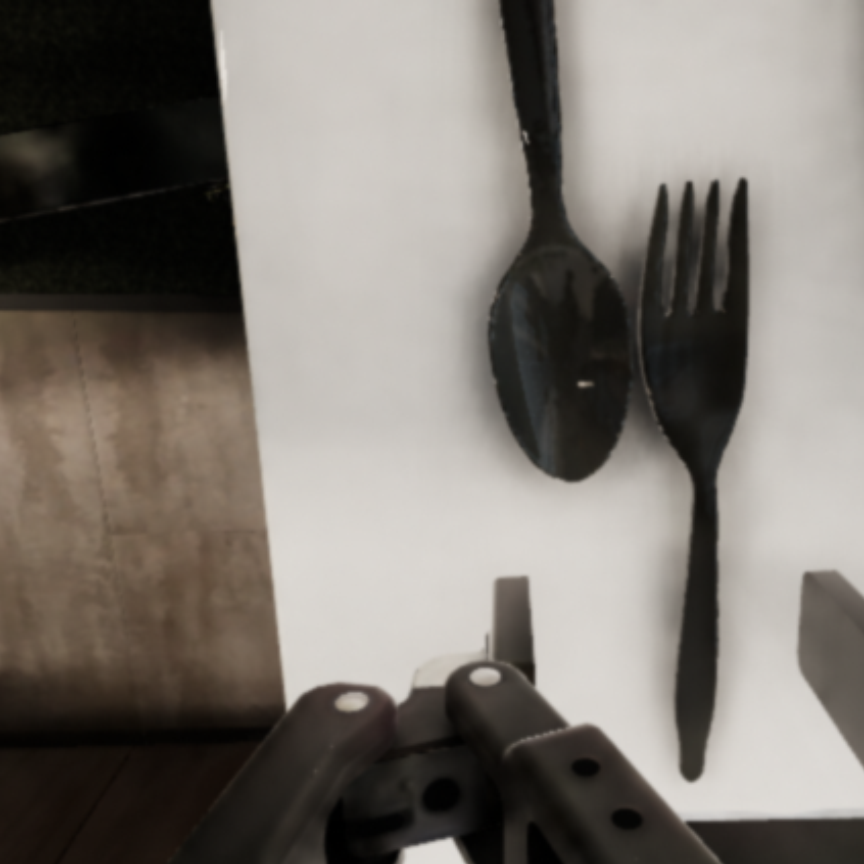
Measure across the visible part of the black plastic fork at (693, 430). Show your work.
Actual span ≈ 14.4 cm
Opposite edges: (693, 187), (693, 782)
Apparent span = 782 − 187 = 595 px
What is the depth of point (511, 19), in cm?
15.5
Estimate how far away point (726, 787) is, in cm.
22.1
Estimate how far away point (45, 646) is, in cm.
114.3
